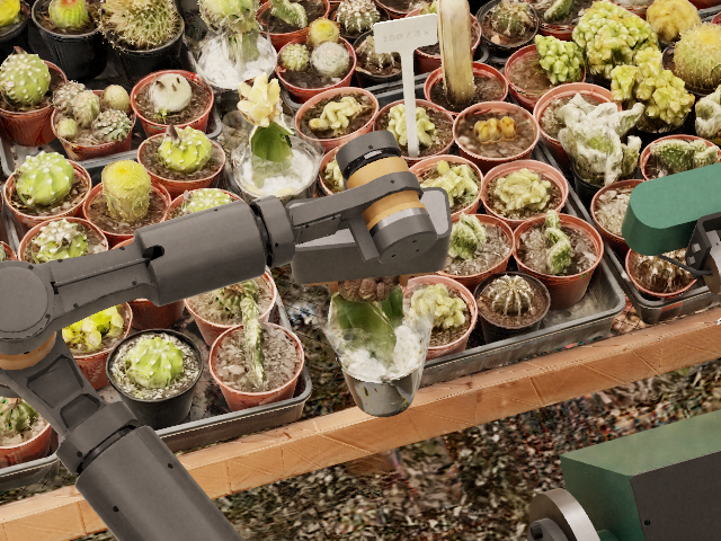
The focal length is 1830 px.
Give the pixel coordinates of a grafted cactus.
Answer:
(382, 319)

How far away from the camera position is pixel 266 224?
139.6cm

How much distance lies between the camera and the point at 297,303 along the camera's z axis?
3.001m

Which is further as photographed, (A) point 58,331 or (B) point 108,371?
(B) point 108,371

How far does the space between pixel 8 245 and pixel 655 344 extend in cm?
73.4

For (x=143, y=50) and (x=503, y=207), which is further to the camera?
(x=143, y=50)

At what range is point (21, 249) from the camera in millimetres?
2021

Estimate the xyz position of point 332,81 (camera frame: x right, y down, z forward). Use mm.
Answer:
(-33, -227, 2204)

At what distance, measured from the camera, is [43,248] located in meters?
1.989

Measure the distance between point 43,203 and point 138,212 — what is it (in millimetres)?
108

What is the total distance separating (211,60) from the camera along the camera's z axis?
2.235 metres

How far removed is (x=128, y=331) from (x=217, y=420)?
144 mm

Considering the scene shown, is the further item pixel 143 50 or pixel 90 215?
pixel 143 50

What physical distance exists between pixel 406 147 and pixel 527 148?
0.140m

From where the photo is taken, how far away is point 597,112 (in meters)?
2.071

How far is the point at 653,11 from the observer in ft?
7.287

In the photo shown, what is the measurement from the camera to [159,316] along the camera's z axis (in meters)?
2.000

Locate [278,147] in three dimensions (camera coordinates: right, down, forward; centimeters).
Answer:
(-9.2, -14.0, 207.1)

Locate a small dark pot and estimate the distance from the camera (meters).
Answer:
(524, 296), 1.939 meters
